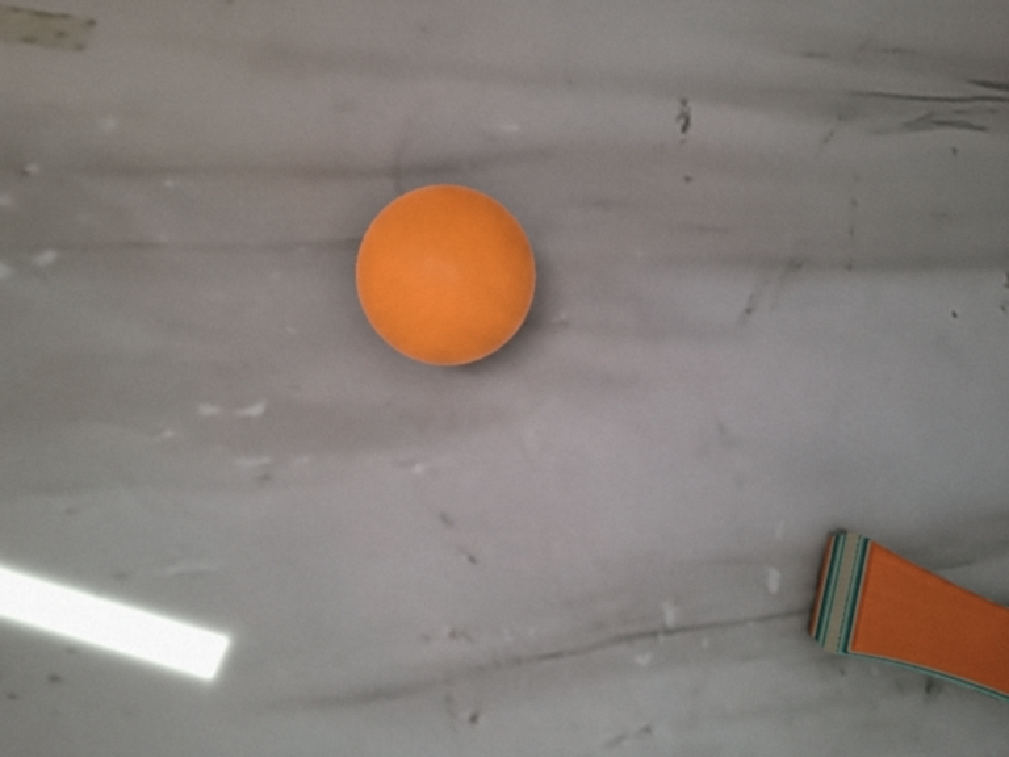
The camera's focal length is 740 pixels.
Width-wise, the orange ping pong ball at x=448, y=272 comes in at 4 centimetres.
